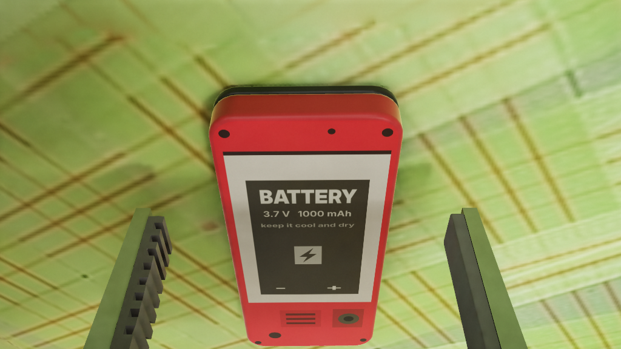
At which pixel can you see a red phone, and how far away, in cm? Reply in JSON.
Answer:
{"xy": [325, 172], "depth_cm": 13.8}

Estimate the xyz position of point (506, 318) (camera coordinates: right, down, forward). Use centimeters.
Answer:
(4.0, 2.9, 11.3)

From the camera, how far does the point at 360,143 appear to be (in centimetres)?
13.1

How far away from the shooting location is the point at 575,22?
0.401 ft

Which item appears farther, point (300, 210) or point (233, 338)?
point (233, 338)

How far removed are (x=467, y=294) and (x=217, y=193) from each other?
0.255 feet

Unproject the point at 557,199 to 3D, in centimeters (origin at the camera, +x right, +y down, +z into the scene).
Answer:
(7.4, 0.8, 16.5)

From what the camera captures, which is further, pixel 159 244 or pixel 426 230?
pixel 426 230

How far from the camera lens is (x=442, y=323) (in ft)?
0.718

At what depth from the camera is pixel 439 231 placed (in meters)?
0.176

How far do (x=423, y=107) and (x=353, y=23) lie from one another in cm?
3.1

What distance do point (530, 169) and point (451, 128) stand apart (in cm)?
3.0

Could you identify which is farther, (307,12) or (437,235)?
(437,235)

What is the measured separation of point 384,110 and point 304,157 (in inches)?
0.88

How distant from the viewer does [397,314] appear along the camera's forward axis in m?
0.214

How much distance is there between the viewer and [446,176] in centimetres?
15.8

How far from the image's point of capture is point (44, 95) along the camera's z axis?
137mm

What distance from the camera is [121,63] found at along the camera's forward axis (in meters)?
0.130
